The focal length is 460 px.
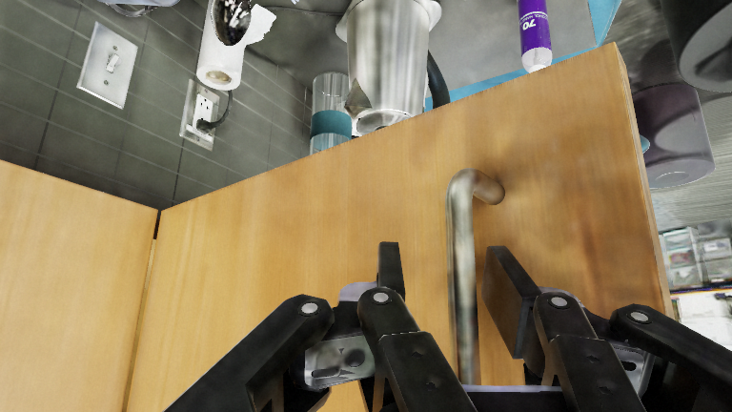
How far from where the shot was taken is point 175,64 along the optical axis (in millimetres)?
783

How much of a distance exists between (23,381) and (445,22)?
83.7cm

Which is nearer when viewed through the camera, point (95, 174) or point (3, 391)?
point (3, 391)

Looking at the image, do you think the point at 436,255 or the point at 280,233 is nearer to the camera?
the point at 436,255

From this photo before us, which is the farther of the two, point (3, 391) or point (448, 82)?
point (448, 82)

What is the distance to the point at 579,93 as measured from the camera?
6.96 inches

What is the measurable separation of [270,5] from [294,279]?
0.74 metres

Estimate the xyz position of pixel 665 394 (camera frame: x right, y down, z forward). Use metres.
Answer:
(0.076, 0.048, 0.117)

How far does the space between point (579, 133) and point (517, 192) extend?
0.103 feet

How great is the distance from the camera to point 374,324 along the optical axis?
109 mm

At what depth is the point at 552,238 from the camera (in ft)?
0.55

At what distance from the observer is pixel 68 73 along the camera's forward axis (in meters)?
0.63

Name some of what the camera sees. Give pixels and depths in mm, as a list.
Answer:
- purple pump bottle [536,13]: 769 mm

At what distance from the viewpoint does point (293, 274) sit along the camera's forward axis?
255 mm

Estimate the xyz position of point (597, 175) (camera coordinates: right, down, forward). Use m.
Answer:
(0.083, -0.011, 0.165)

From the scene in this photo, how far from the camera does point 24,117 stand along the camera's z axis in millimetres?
573

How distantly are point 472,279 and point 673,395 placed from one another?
5.9cm

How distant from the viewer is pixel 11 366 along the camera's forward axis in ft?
0.92
